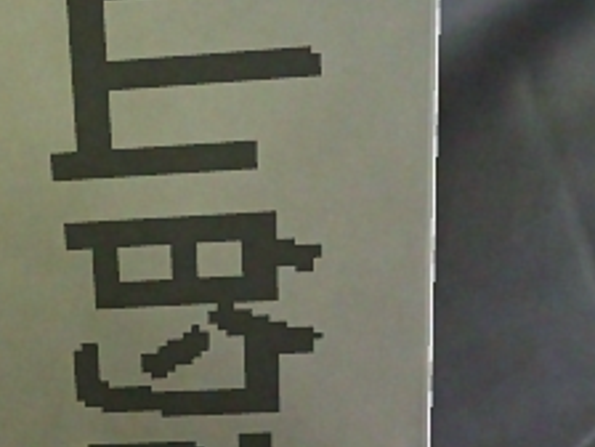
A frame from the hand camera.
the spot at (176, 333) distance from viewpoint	10.2 centimeters
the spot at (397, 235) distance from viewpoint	9.7 centimeters
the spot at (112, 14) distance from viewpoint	9.4 centimeters
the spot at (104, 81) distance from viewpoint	9.5 centimeters
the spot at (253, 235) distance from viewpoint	9.8 centimeters
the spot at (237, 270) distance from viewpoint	10.0 centimeters
